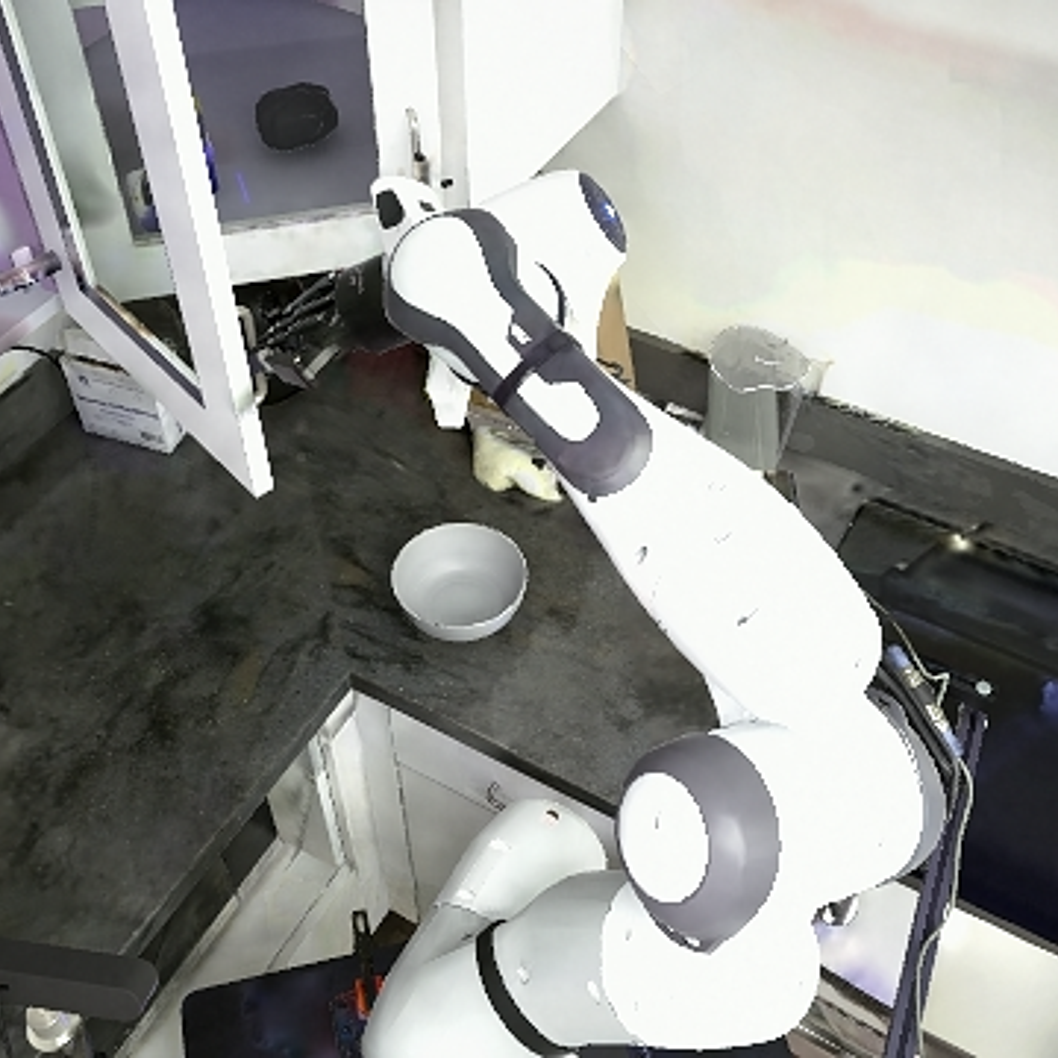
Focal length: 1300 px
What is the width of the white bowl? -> The white bowl: about 0.17 meters.
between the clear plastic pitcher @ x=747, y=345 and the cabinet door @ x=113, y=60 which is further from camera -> My answer is the clear plastic pitcher.
